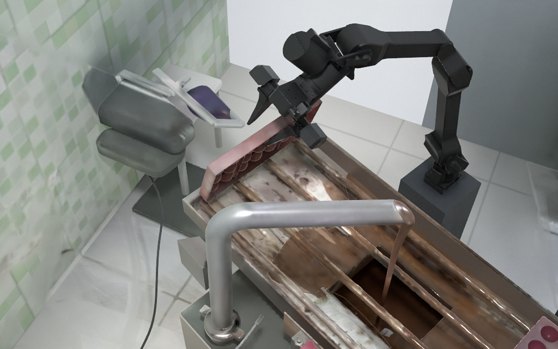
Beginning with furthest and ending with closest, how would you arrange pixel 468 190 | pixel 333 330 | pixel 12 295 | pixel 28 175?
pixel 12 295 → pixel 28 175 → pixel 468 190 → pixel 333 330

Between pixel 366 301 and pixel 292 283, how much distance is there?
5.45 inches

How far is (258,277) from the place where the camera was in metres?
1.269

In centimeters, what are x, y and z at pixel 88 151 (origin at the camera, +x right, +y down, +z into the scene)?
(-66.9, -8.1, 241.4)

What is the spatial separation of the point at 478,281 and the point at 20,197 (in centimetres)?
144.5

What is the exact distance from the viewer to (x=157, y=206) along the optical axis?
2.774 metres

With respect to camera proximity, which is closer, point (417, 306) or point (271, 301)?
point (271, 301)

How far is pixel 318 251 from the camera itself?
1.310 metres

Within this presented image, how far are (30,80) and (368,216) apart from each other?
1.326 meters

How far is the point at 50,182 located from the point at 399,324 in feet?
4.731

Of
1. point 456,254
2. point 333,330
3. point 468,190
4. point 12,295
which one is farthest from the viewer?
point 12,295

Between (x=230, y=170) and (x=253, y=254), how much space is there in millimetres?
166

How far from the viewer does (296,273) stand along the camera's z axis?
131.8 cm

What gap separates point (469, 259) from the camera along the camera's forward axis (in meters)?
1.304

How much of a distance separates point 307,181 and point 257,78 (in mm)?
280

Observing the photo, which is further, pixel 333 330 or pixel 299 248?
pixel 299 248

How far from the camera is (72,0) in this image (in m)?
2.047

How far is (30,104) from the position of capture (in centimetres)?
202.7

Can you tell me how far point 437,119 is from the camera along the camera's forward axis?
151.1 centimetres

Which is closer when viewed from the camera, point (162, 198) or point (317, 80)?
point (317, 80)

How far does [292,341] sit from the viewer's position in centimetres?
118.0

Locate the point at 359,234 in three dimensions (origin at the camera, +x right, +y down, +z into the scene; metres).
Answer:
(0.156, 0.117, 1.336)

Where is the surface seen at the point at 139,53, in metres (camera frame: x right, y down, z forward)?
(-0.510, -0.440, 2.515)
